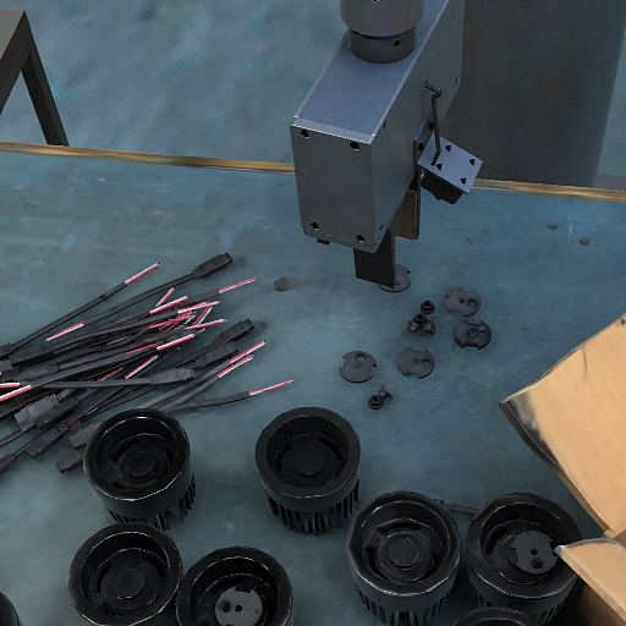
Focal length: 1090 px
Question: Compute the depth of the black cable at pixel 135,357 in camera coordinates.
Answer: The distance from the camera to the black cable at pixel 135,357 comes out to 70.1 cm.

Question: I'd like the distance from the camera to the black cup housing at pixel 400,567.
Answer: From the lens, the black cup housing at pixel 400,567 is about 57.6 cm away.

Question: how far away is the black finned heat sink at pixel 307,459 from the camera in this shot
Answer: From the lens, the black finned heat sink at pixel 307,459 is about 61.8 cm away.

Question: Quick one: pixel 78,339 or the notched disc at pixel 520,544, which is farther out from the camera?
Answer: Of the notched disc at pixel 520,544 and pixel 78,339, the one farther from the camera is pixel 78,339.

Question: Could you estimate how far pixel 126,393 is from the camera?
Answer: From the viewpoint of this photo, pixel 126,393 is 69.4 cm away.

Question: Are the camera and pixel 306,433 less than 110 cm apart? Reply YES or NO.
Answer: YES.

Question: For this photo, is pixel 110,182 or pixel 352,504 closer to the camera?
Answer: When pixel 110,182 and pixel 352,504 are compared by distance to the camera, the closer is pixel 352,504.

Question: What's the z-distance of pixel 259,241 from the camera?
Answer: The estimated depth of pixel 259,241 from the camera is 77.3 cm.

